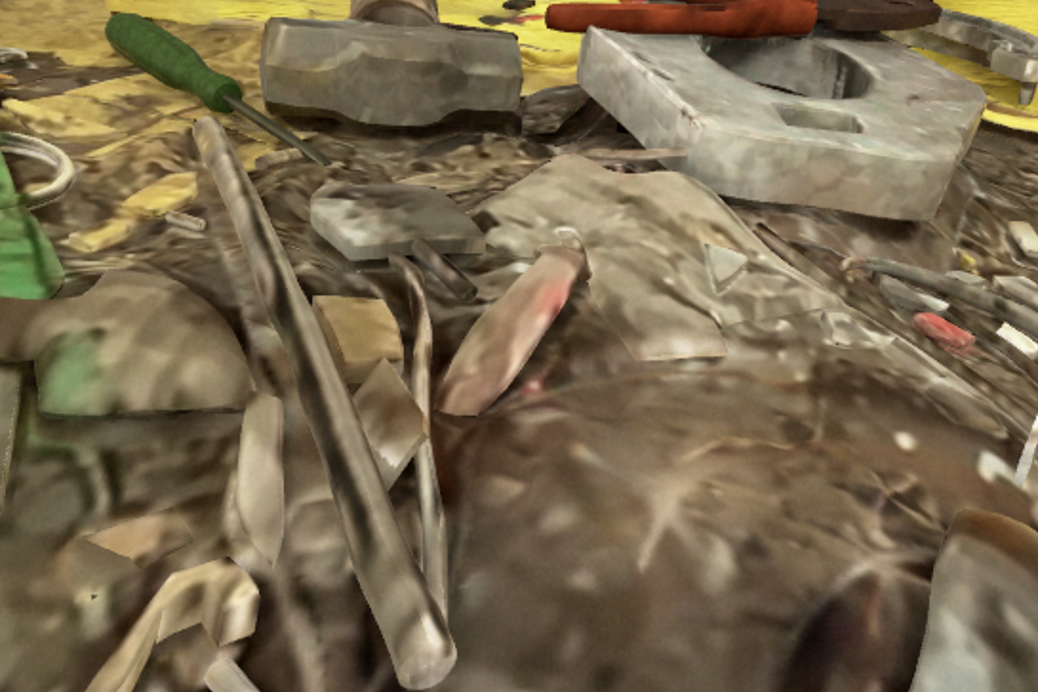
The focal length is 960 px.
Operator: With the gripper opened to 30 millimeters, will the pale elongated flake located at column 259, row 452 fit between the fingers?
Robot: yes
Operator: Depth estimate for the thin rod located at column 345, row 435, please. Measure in mm. Just the number.
Robot: 200
Operator: How far from the camera would you say the hammer is (mm)? Just the number.
Robot: 393
Operator: Can you tell how far the beige curled strip located at column 227, row 620 is from the camera (mm)? Just the number.
Robot: 187
